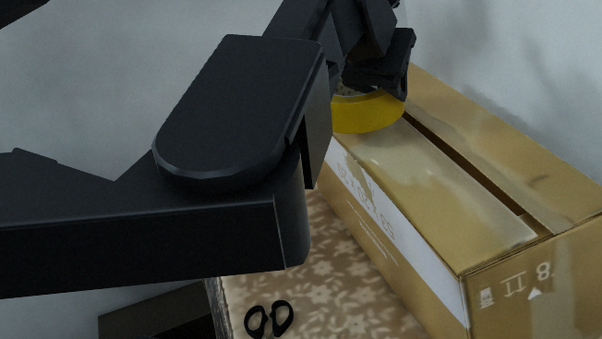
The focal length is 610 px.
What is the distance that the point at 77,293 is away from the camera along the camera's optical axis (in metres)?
1.408

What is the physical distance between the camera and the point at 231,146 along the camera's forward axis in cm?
38.7

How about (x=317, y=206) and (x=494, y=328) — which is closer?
(x=494, y=328)

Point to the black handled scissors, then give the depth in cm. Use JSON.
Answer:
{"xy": [288, 321], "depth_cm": 84.5}

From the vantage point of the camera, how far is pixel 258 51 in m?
0.472

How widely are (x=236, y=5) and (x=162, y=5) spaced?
132 millimetres

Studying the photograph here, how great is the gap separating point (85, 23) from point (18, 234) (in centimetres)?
84.8

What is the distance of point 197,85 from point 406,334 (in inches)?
19.14

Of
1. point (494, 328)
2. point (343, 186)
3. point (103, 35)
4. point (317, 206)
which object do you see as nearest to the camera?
point (494, 328)

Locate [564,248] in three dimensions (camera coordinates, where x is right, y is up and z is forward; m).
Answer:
(0.269, -0.081, 0.586)

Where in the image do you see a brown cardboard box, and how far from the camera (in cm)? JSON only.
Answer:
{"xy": [415, 199], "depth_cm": 68.2}

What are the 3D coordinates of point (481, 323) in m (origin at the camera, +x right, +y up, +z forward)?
(0.186, -0.159, 0.604)

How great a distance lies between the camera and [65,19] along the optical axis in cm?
114.3

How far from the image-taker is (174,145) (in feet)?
1.288

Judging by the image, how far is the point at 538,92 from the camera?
828mm

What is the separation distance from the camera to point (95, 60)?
1.186 m

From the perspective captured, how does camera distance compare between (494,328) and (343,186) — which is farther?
(343,186)

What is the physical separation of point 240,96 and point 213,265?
0.115m

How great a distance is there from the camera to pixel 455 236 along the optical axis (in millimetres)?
612
